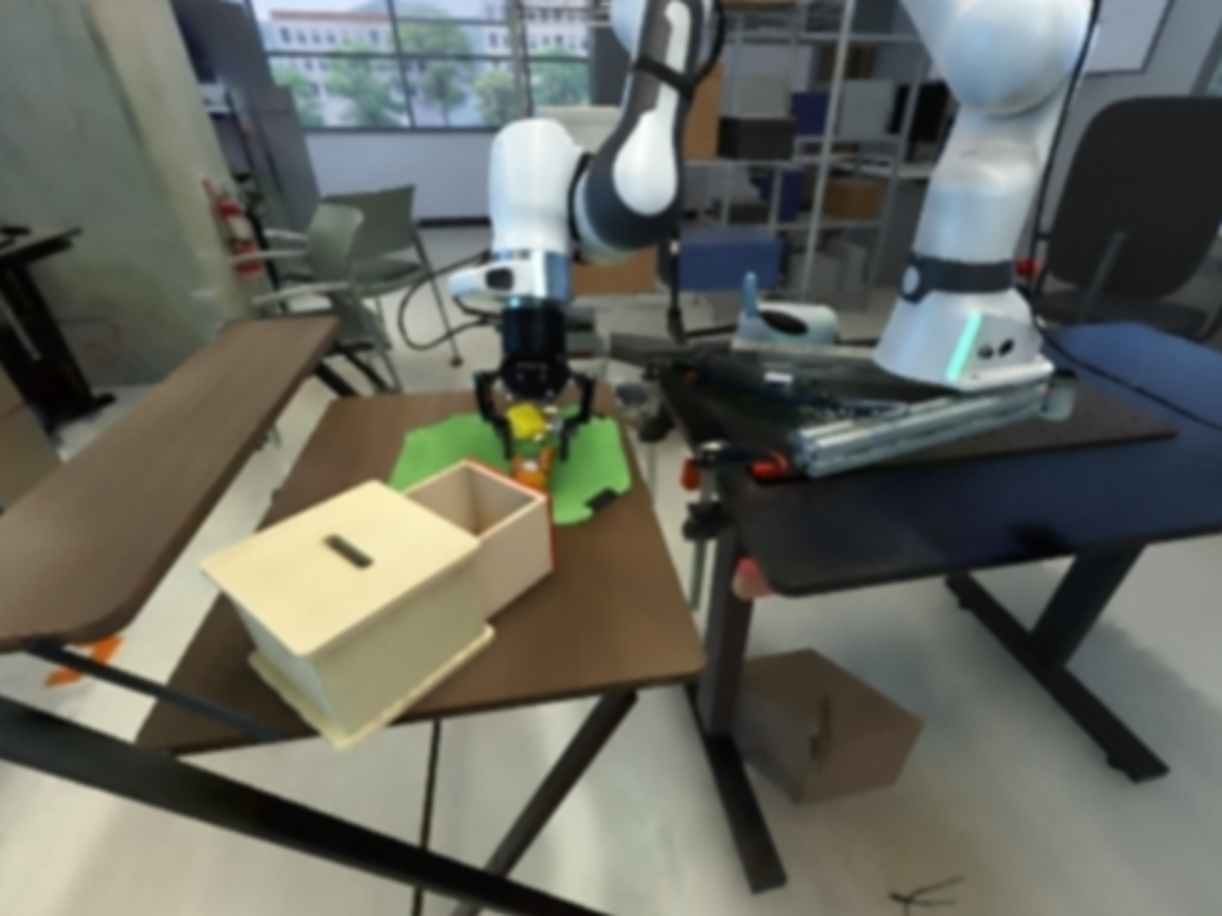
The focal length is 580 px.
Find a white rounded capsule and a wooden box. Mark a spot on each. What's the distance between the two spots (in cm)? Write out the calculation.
White rounded capsule: pixel (810, 322), depth ≈ 89.3 cm
Wooden box: pixel (357, 621), depth ≈ 38.7 cm
Difference across the image ≈ 58.6 cm
Depth difference = 89.3 - 38.7 = 50.6 cm
Straight-line distance = √(difference across the image² + depth difference²) = √(58.6² + 50.6²) = 77.4 cm
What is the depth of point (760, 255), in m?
1.94
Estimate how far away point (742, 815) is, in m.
1.04
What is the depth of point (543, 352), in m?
0.63
